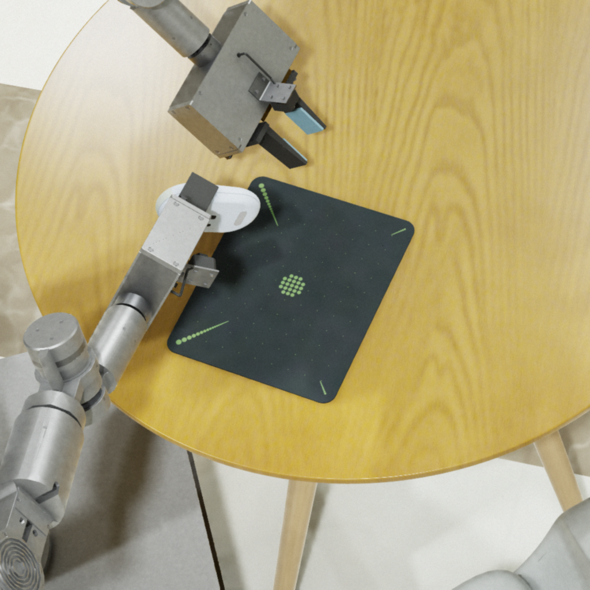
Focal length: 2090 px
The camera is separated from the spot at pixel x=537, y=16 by 8.2 feet.
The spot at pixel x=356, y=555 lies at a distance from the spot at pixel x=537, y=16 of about 2.9 feet.
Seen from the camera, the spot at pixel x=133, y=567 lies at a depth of 8.4 feet.
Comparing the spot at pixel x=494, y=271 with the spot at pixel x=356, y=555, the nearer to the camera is the spot at pixel x=494, y=271.
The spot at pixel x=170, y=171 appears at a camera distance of 8.0 feet.
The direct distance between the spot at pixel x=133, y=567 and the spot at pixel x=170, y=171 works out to 1.6 feet.
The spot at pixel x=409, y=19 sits 8.3 feet from the camera.
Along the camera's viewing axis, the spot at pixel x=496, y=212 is 7.8 feet out.
